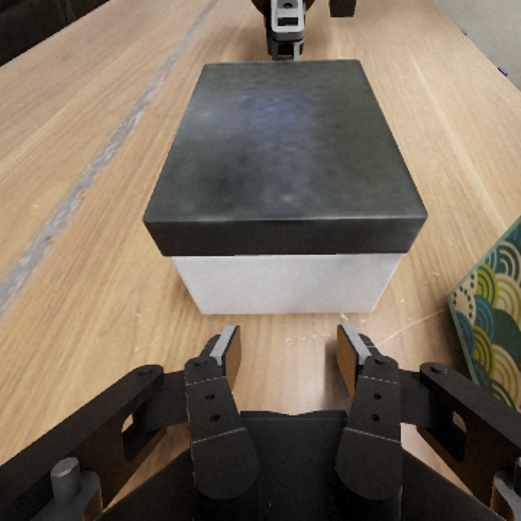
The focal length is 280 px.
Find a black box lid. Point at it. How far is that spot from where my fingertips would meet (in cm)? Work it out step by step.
Where the fingertips would meet: pixel (289, 345), depth: about 14.9 cm
Black box lid: pixel (242, 184), depth: about 12.3 cm
Forward = object depth - fingertip depth = 12.3 - 14.9 = -2.6 cm
Right of the fingertips: about -2.1 cm
Down from the fingertips: about -7.7 cm
Distance = sqrt(forward^2 + right^2 + down^2) = sqrt((-2.6)^2 + (-2.1)^2 + (-7.7)^2) = 8.4 cm
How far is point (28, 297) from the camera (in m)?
0.19
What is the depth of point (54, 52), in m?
0.47
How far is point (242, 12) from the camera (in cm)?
58.7
